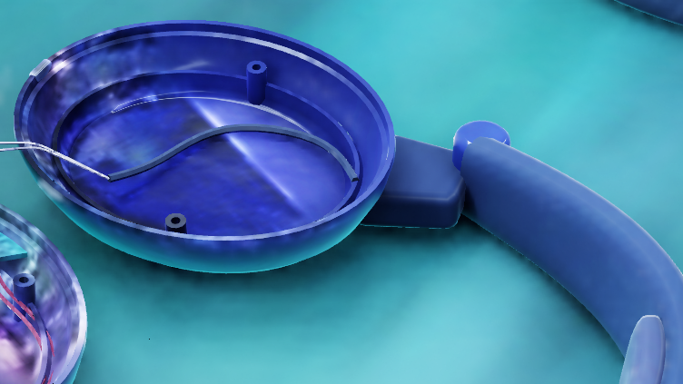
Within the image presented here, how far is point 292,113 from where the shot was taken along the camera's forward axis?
488 millimetres

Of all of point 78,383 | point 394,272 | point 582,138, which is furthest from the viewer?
point 582,138

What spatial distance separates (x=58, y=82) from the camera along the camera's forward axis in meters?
0.484

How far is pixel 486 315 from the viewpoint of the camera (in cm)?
46.2

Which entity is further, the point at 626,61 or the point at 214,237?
the point at 626,61

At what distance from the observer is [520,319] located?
46.1 cm

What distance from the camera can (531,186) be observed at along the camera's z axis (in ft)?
1.513

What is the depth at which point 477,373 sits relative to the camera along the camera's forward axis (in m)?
0.448

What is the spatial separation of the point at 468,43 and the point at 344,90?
0.068 m

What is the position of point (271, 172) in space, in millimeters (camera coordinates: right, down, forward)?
(-15, -4, 477)

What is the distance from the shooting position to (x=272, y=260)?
1.485ft

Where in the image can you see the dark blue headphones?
[103, 108]

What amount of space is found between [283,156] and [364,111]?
0.021 meters

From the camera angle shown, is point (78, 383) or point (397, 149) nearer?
point (78, 383)

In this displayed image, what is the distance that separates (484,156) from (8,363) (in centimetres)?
11.1

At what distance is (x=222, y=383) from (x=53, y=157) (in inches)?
2.63

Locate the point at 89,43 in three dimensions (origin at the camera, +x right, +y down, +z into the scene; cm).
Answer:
(-5.6, -3.3, 48.7)

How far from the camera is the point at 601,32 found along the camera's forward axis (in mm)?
545
